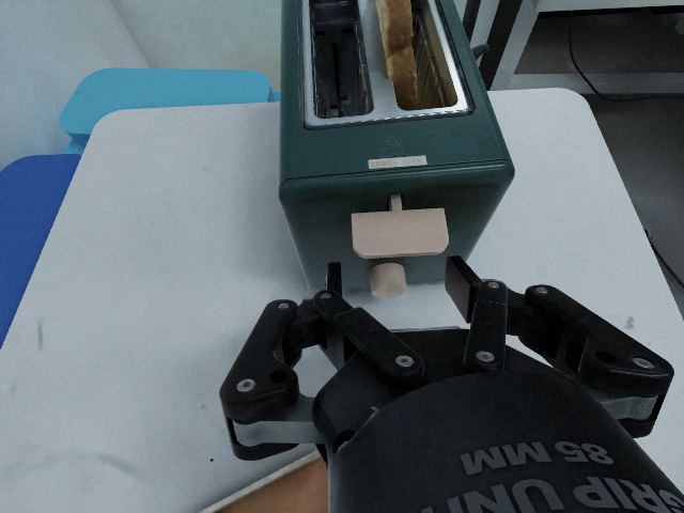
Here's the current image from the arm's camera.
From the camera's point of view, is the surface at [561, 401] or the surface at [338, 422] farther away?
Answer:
The surface at [338, 422].
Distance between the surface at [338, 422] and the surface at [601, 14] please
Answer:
Approximately 71.2 inches.
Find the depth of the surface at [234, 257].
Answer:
Approximately 13.8 inches.
